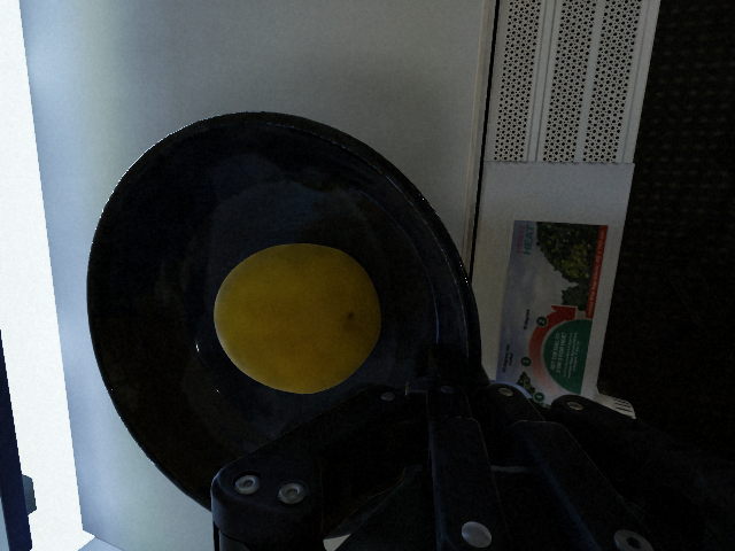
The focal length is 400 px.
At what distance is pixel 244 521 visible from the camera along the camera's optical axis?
0.249 ft

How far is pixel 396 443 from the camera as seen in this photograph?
11.3 cm

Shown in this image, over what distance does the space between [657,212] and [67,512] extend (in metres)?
1.08

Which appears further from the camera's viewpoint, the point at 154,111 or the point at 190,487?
the point at 154,111

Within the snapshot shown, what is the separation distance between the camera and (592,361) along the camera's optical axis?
1.196 feet

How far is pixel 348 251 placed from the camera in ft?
0.67

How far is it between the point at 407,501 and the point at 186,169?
0.17 meters

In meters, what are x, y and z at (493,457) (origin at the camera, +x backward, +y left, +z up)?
(-0.121, -0.038, -0.056)

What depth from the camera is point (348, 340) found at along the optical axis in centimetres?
15.8

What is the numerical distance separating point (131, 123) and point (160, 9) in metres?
0.08

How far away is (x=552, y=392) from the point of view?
0.38 metres

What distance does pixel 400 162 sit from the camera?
0.23 m

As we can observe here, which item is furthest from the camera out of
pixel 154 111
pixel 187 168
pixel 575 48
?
pixel 575 48

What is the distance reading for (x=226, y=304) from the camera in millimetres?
166

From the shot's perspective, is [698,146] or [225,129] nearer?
[225,129]

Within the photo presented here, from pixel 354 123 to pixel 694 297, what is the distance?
90.4 cm

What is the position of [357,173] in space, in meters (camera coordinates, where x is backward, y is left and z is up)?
(-0.171, 0.004, 0.044)
